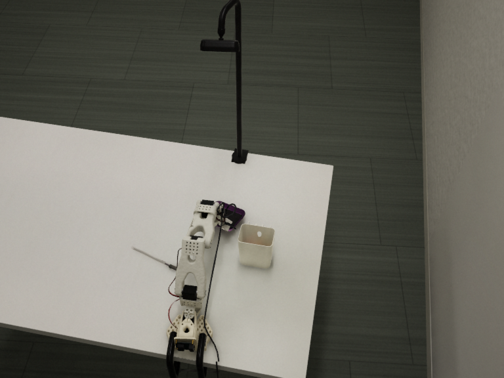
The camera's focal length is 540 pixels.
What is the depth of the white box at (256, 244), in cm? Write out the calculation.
Real span ≈ 8.9 cm
Endpoints: (238, 241), (272, 247)
Apparent span = √((272 − 238)² + (247 − 241)²) = 35 px
Depth = focal length × real span / apparent span = 540 × 8.9 / 35 = 137.3 cm
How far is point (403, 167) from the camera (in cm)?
267.9
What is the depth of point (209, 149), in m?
1.725
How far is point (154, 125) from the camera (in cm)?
285.8
